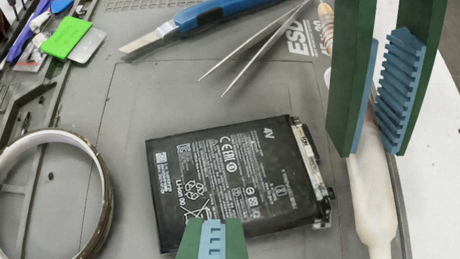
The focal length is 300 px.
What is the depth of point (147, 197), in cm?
15.6
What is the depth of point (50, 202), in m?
0.153
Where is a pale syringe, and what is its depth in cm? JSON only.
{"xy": [371, 224], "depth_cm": 10.2}
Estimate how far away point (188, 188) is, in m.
0.151
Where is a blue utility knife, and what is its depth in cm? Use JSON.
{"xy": [185, 24], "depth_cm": 20.2}
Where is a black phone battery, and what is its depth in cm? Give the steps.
Pixel: (188, 168)
Edges: (151, 196), (318, 169)
Apparent span = sqrt((318 - 151)^2 + (196 - 169)^2) = 169 px
Physical span ≈ 8.9 cm
Distance = focal length * physical span / apparent span = 300 * 8.9 / 169 = 15.8 cm
